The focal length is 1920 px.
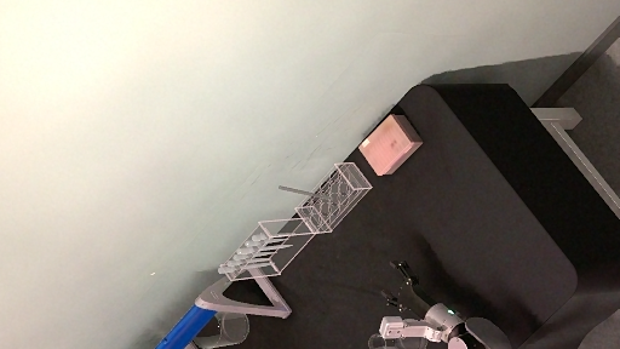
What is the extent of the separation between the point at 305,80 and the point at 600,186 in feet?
3.458

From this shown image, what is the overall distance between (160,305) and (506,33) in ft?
3.327

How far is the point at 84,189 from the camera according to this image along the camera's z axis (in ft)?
12.193

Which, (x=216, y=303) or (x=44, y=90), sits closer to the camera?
(x=44, y=90)

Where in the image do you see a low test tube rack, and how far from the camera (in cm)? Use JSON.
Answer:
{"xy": [355, 181], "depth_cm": 432.0}

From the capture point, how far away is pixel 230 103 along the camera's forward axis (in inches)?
149.49

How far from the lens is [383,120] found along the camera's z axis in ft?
14.205

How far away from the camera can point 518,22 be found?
435.6 centimetres

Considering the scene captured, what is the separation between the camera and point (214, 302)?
14.174ft

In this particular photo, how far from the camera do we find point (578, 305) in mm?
4164

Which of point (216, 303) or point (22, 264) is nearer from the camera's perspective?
point (22, 264)

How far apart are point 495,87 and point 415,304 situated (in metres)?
0.631

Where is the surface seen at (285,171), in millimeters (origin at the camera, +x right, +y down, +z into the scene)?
(-55, -7, 4242)

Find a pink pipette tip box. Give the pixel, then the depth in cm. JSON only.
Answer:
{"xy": [395, 133], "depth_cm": 424.6}

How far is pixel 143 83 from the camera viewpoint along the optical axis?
11.507ft

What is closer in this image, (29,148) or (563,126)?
(29,148)

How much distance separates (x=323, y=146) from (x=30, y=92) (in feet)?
3.595

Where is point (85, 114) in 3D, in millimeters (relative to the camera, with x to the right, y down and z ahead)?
(-406, -108, 3471)

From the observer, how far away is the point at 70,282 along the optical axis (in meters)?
4.037
